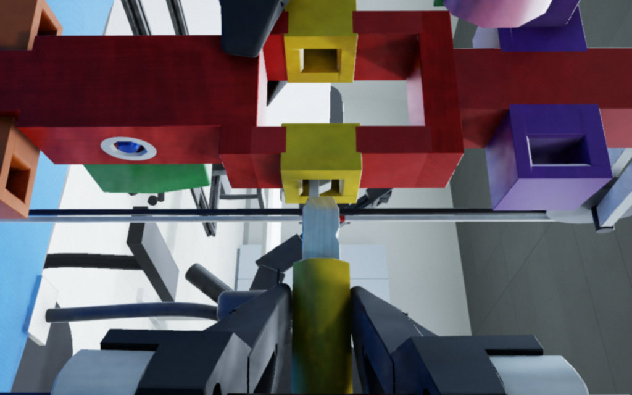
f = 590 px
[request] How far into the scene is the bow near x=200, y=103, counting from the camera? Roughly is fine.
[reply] I'd estimate 19 centimeters.
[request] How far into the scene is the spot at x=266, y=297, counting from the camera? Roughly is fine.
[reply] I'd estimate 17 centimeters.
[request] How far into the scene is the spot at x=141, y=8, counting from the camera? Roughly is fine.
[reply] I'd estimate 77 centimeters.
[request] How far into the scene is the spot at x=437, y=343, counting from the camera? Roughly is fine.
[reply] I'd estimate 11 centimeters.
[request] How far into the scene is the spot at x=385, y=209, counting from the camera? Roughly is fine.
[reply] I'd estimate 32 centimeters.
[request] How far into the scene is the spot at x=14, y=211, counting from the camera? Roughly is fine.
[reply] I'd estimate 20 centimeters.
